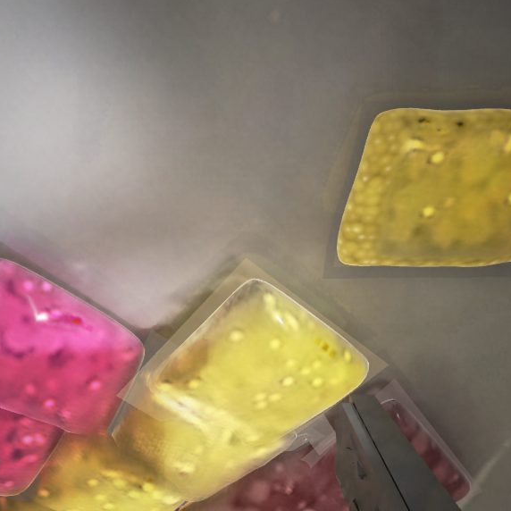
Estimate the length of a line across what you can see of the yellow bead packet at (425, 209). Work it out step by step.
True size ~ 4.3 cm
Edges: (425, 102), (425, 276)
Size in pixels = 276 - 102 = 174 px
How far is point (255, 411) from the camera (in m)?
0.175
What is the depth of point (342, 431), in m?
0.107
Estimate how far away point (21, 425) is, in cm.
17.8
